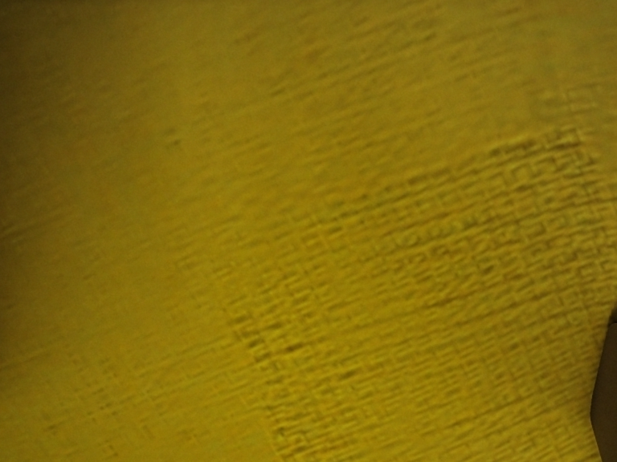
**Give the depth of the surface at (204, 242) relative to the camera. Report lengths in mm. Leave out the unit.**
82

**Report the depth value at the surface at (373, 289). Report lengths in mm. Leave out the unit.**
83

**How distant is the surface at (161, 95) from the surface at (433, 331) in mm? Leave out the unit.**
31

